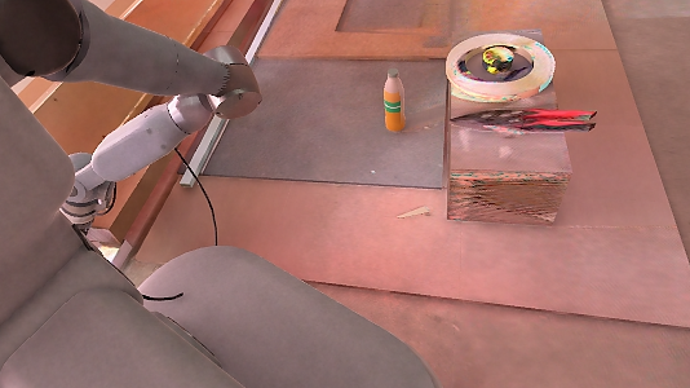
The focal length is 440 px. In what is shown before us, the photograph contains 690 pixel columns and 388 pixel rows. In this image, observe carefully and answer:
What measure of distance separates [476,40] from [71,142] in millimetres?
1114

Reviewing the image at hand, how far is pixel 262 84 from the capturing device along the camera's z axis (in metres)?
1.50

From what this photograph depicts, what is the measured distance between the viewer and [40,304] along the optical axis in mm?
511

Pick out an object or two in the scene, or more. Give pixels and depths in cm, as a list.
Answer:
- low brown box (480, 186): 97.4 cm
- red handled snips (513, 120): 98.7 cm
- long thin strip (275, 3): 182.0 cm

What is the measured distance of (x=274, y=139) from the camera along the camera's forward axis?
4.353 ft

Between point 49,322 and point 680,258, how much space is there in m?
1.13

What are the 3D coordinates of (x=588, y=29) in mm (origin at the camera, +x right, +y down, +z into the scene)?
(804, -547, 1485)

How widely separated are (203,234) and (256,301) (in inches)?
18.57

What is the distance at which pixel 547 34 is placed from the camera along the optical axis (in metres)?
1.50

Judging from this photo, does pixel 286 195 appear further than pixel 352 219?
Yes

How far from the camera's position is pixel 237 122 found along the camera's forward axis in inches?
55.00

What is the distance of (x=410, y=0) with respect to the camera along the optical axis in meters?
1.73

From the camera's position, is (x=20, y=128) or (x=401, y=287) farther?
(x=401, y=287)

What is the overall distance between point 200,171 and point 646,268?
3.659 feet

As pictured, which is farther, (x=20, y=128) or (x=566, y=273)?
(x=566, y=273)

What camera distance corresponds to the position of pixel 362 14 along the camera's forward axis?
5.599ft

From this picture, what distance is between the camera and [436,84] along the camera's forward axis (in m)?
1.39

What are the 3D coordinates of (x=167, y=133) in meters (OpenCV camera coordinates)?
(-0.315, -0.107, 0.771)
